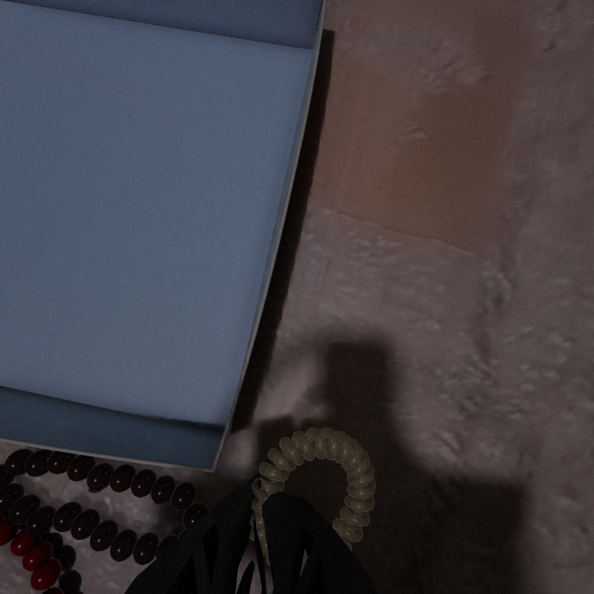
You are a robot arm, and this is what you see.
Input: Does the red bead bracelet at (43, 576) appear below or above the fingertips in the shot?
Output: In the shot, the red bead bracelet at (43, 576) is below the fingertips.
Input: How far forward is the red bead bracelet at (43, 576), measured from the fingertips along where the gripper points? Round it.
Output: Roughly 1 centimetre.
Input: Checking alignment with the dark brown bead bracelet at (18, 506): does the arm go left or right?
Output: left
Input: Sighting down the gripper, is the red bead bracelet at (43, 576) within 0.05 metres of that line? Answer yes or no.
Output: No
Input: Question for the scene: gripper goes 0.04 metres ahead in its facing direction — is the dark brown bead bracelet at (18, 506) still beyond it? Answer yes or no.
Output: No
